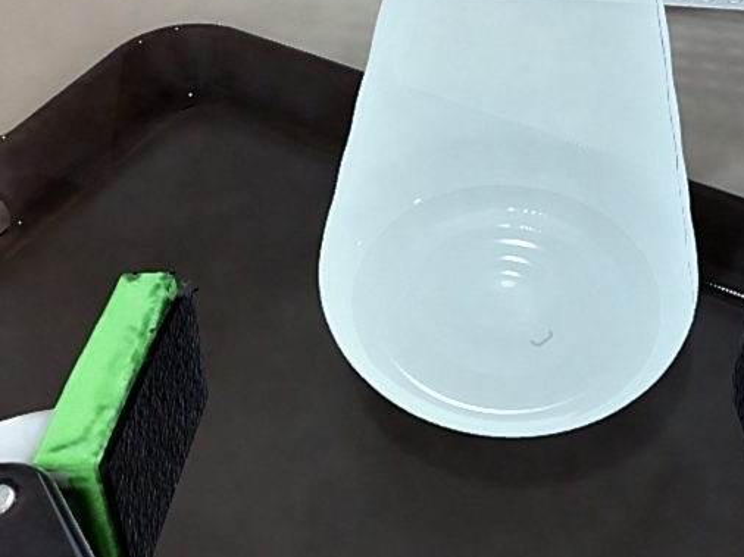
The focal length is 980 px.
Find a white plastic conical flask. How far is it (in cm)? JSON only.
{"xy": [530, 199], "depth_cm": 20.5}
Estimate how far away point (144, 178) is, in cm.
36.0
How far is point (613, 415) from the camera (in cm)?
28.9
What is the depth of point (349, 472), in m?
0.275
